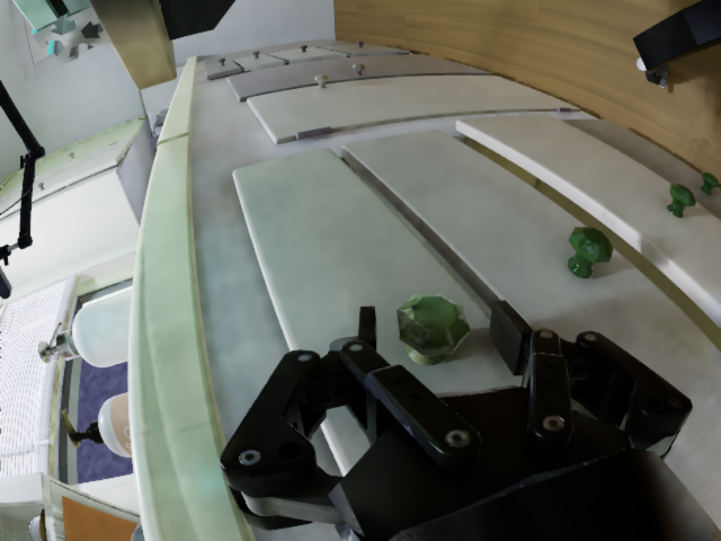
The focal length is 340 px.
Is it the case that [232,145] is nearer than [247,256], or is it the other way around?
[247,256]

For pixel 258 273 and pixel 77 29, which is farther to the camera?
pixel 258 273

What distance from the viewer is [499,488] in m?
0.061

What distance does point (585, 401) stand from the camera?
111 millimetres

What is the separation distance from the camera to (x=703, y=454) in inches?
4.08

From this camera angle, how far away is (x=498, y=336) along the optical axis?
0.508 feet

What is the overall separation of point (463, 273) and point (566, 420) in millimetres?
165

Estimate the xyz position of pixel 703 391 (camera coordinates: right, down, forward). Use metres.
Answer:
(0.220, 0.078, 0.131)

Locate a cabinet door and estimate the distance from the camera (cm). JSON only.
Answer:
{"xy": [302, 112], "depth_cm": 49.8}

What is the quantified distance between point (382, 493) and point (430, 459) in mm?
15

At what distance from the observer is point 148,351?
0.560ft

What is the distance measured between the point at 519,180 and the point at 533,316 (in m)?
0.179

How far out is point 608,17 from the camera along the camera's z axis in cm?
48.6

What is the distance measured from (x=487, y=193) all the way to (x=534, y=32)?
2.615 feet

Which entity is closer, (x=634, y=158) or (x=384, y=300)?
(x=384, y=300)

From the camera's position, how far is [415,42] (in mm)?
1194

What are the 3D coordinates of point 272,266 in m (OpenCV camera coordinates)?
(-0.058, -0.003, 0.222)

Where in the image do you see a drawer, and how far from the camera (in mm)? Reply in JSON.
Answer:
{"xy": [215, 74], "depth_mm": 888}

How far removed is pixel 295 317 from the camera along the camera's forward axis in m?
0.190
